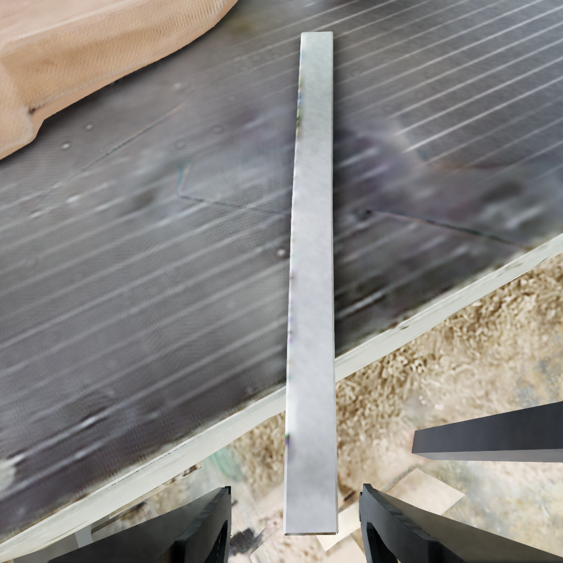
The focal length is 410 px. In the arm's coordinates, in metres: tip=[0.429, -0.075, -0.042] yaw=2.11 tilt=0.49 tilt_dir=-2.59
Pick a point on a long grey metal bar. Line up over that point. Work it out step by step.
Long grey metal bar: at (308, 268)
Where the gripper would land: (295, 500)
Gap right in the image ≈ 0.008 m
Gap up in the image ≈ 0.097 m
Image right, in the arm's axes = (cos(yaw), sin(yaw)) = (cos(2.11), sin(2.11)) = (-0.513, 0.858)
Image up, in the arm's axes = (-sin(yaw), cos(yaw)) = (-0.858, -0.513)
Move = gap right × image right + gap up × image up = 0.008 × (-0.513, 0.858) + 0.097 × (-0.858, -0.513) = (-0.087, -0.043) m
Goal = tip + move = (0.429, -0.075) + (-0.087, -0.043) = (0.342, -0.118) m
Distance to move = √((-0.087)² + (-0.043)²) = 0.097 m
Lined up already (within 0.02 m)? 0.097 ≥ 0.02, so no
